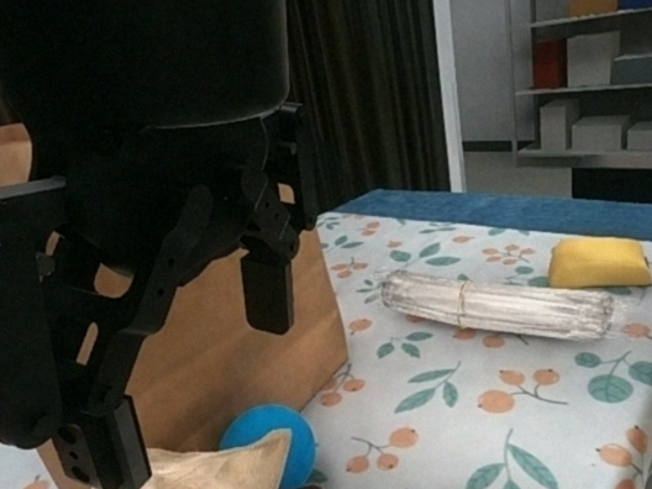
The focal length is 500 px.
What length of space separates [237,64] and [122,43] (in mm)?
25

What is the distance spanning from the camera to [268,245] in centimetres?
21.7

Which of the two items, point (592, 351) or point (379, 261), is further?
point (379, 261)

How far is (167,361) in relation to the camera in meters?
0.316

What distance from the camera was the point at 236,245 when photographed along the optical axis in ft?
0.628

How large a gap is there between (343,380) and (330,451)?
8.2 centimetres

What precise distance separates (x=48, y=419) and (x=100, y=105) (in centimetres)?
7.5

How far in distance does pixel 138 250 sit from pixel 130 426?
5.4 cm

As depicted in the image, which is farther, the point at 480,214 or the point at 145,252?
the point at 480,214

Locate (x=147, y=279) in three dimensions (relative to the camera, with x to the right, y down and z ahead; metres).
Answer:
(-0.046, 0.010, 0.145)

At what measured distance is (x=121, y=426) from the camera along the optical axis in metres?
0.155

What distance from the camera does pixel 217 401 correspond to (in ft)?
1.145

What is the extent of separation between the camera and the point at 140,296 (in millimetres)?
145

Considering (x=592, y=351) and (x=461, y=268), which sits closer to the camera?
(x=592, y=351)

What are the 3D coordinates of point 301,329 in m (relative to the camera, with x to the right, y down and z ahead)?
(-0.016, 0.071, 0.415)

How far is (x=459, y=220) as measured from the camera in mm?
750

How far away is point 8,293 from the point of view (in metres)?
0.117
